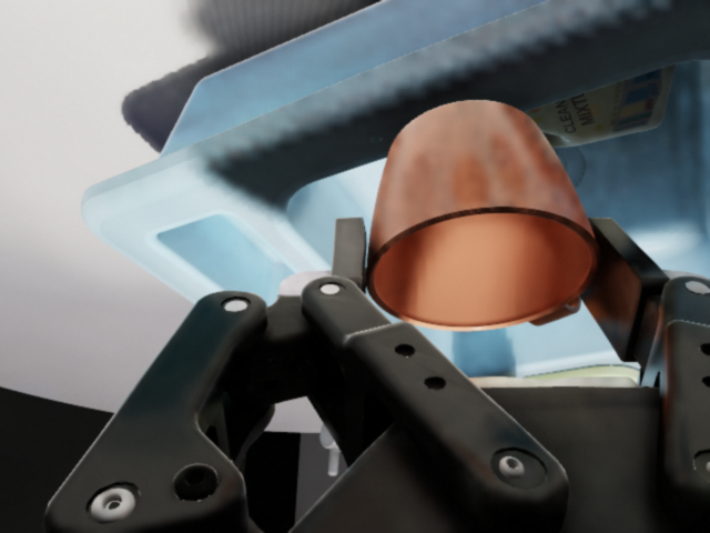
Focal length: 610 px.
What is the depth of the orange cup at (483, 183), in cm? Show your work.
Real size ≈ 6.5 cm
Edge pixels: (483, 99), (483, 329)
Size in the image = 329 - 99 = 230 px
Depth = focal length * real size / size in the image = 610 * 6.5 / 230 = 17.2 cm
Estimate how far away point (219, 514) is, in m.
0.07
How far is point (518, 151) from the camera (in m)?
0.14
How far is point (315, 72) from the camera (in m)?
0.24
